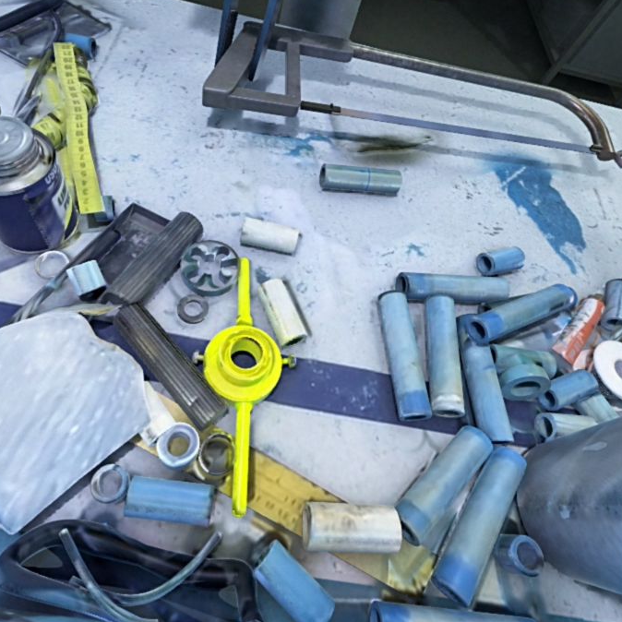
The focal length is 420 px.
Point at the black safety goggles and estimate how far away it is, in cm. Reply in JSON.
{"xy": [92, 565], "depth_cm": 22.7}
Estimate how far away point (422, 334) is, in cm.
36.3
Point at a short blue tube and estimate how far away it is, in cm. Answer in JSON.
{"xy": [578, 381], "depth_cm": 34.0}
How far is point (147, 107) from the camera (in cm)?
44.8
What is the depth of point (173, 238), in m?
0.339
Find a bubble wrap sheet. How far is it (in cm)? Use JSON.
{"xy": [12, 433], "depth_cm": 24.4}
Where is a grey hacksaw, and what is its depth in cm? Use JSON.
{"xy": [232, 80], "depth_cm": 39.8}
